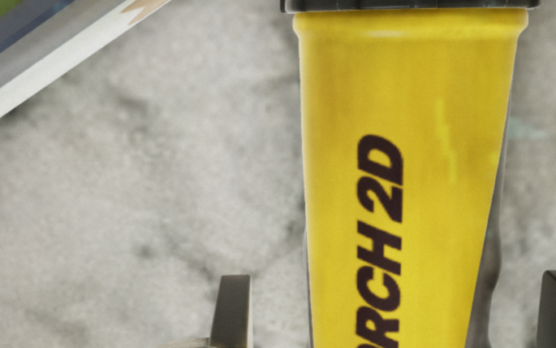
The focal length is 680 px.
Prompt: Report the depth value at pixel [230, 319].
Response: 13.5 cm

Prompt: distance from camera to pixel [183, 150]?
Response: 17.9 cm

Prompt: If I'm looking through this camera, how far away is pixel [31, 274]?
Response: 18.7 cm

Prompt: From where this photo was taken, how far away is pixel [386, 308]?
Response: 13.8 cm

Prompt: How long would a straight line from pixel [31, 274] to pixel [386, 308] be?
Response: 10.3 cm

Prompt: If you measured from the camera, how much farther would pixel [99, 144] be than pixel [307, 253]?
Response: 2.5 cm

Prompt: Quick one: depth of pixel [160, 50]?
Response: 17.2 cm

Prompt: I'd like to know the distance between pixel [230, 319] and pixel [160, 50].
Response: 7.4 cm

